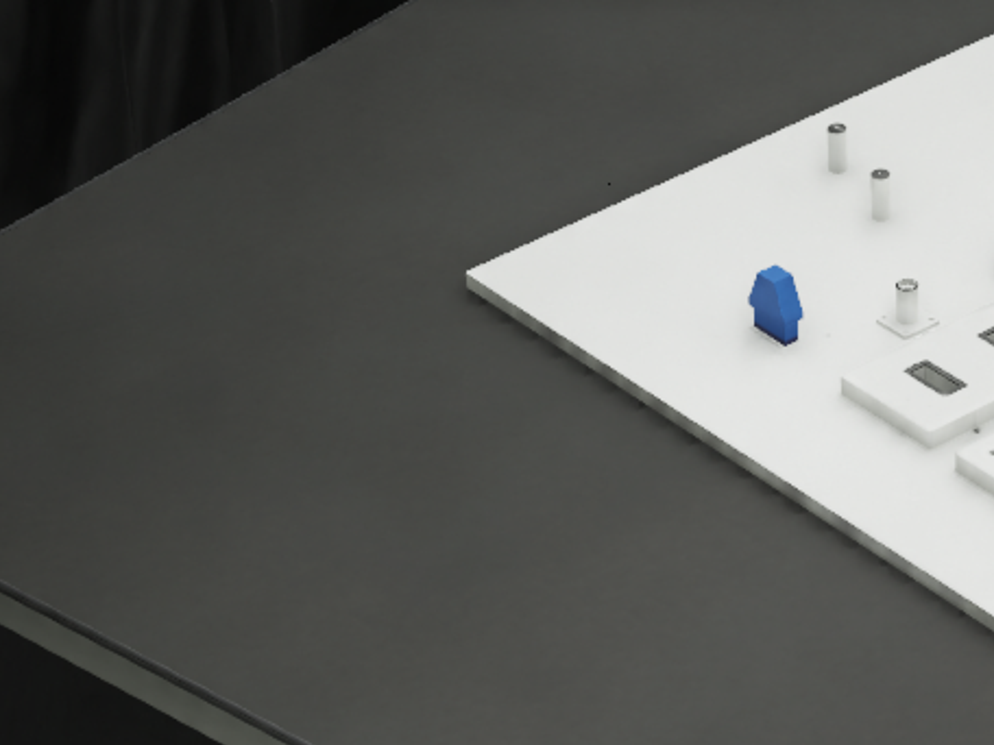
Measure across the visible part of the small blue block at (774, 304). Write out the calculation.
Actual size ≈ 3.0 cm
Edge pixels: (765, 270), (786, 346)
Apparent size = √((786 - 765)² + (346 - 270)²) = 79 px
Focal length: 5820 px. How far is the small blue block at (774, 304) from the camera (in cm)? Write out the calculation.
Distance from the camera = focal length × actual size / apparent size = 5820 × 3.0 / 79 = 221.0 cm
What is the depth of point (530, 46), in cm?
236.3
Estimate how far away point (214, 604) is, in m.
2.051
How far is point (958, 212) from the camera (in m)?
2.233
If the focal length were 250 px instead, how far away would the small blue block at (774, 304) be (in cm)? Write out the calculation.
Distance from the camera = focal length × actual size / apparent size = 250 × 3.0 / 79 = 9.5 cm
